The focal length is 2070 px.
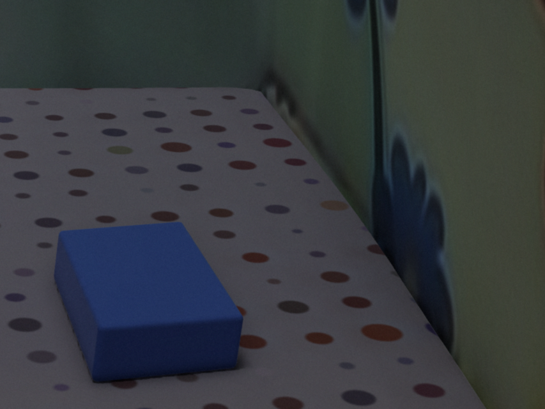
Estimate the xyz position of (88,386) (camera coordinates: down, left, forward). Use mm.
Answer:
(38, 39, 434)

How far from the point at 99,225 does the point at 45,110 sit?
11.0cm

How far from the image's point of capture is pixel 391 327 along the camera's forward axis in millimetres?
476

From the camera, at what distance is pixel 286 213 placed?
0.553m

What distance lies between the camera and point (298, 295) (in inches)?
19.41

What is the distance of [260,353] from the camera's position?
1.500 feet

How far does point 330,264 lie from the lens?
20.28 inches

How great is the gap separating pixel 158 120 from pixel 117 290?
185 mm

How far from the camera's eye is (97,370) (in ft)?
1.427

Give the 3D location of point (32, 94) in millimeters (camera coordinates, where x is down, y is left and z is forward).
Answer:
(-35, 76, 654)

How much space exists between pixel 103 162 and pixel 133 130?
3.6 centimetres

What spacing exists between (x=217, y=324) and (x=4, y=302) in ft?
0.204

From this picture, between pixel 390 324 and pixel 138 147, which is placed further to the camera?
pixel 138 147

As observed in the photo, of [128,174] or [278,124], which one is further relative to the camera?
[278,124]

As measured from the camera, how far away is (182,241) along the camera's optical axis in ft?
1.602

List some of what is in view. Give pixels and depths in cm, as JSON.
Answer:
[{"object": "blue block", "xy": [132, 306], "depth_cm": 44.4}]

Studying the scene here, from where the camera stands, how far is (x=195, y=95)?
0.663 m

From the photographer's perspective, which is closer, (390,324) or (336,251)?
(390,324)
